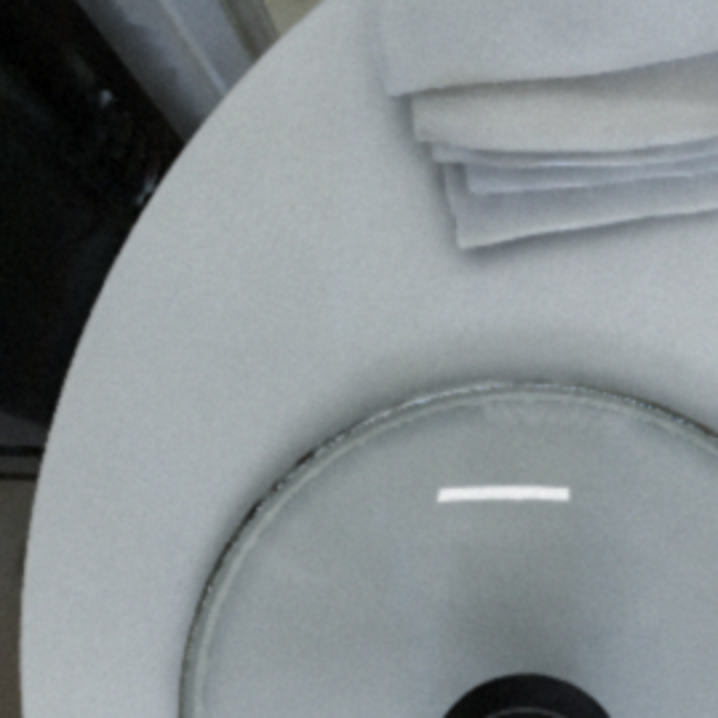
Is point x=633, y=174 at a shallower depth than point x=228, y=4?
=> Yes.
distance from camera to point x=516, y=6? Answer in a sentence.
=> I'd estimate 26.9 cm.
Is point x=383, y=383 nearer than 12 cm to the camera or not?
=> No.
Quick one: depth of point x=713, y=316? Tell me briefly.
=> 25.8 cm, roughly.
